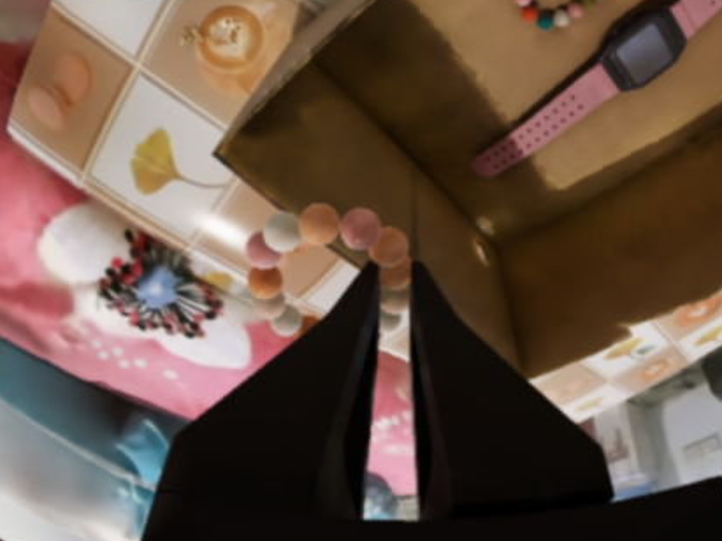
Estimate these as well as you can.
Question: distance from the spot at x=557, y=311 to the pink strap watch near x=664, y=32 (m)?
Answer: About 0.188 m, straight-line.

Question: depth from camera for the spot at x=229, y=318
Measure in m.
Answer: 0.400 m.

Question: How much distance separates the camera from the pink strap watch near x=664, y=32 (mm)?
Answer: 179 mm from the camera.

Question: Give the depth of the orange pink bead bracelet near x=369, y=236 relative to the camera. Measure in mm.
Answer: 102 mm from the camera.

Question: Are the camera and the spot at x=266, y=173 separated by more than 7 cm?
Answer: yes

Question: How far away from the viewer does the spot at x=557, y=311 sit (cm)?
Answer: 27.2 cm, roughly.

